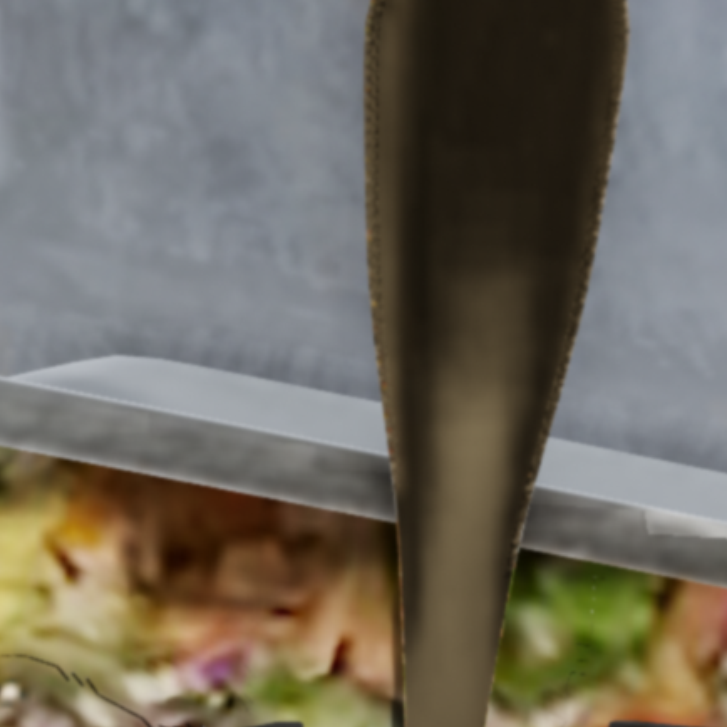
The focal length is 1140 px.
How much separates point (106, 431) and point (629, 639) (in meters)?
0.078

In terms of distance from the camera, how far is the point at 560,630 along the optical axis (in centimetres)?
14.4

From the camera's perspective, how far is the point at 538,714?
0.144m

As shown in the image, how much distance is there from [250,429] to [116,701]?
0.068 meters

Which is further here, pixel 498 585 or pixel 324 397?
pixel 324 397

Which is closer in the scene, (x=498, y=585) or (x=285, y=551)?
(x=498, y=585)

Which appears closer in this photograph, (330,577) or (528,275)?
(528,275)

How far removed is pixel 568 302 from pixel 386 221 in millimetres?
15

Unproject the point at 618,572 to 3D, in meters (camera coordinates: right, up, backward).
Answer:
(0.032, -0.026, -0.145)

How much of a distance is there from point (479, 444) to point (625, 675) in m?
0.065

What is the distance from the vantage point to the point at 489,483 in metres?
0.093

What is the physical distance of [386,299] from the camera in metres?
0.086

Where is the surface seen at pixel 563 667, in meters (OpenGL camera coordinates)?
(0.025, -0.038, -0.143)

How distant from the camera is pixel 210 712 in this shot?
5.79 inches

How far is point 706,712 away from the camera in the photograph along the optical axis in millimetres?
144

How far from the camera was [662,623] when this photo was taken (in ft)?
0.474

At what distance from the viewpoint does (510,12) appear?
2.93 inches

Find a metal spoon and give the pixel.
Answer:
[525,144]
